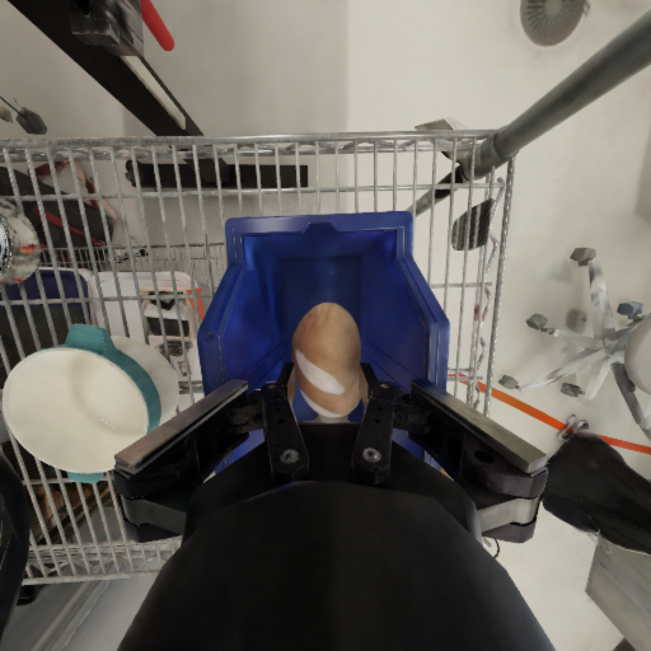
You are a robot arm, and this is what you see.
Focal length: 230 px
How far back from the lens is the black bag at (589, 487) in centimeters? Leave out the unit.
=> 98.7
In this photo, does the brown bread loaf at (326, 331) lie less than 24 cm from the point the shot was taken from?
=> Yes.
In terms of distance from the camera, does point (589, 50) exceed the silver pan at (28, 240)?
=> Yes.
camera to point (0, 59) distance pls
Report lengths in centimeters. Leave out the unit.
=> 77.3
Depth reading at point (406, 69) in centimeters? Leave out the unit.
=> 81.3
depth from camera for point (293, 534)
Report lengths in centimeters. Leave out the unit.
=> 3.3
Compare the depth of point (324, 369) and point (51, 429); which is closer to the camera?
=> point (324, 369)
